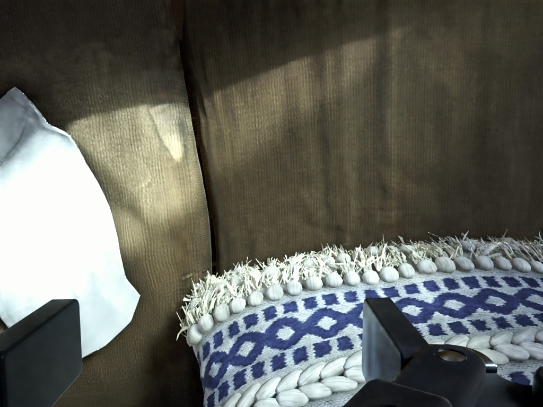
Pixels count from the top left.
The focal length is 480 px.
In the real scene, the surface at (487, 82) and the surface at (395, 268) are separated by 24.9 cm, point to point.
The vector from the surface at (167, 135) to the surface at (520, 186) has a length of 44.6 cm.
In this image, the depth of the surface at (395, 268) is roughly 54.2 cm.
